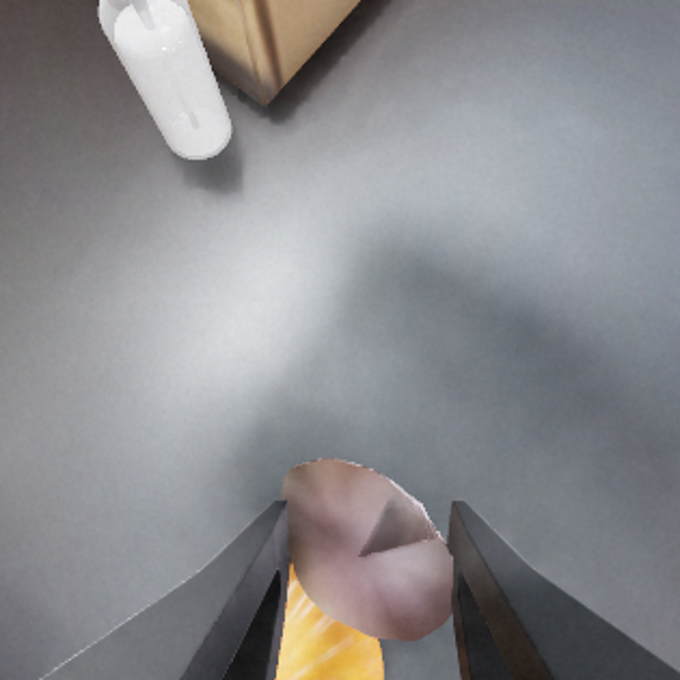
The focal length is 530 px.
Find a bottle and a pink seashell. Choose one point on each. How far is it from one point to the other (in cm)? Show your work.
Bottle: pixel (147, 16), depth ≈ 13.8 cm
Pink seashell: pixel (363, 514), depth ≈ 11.1 cm
Offset across the image ≈ 13.7 cm
Depth offset = 13.8 - 11.1 = 2.7 cm
Total distance = √(offset across the image² + depth offset²) = √(13.7² + 2.7²) = 14.0 cm
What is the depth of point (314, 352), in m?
0.18
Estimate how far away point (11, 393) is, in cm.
17.8
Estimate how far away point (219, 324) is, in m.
0.18
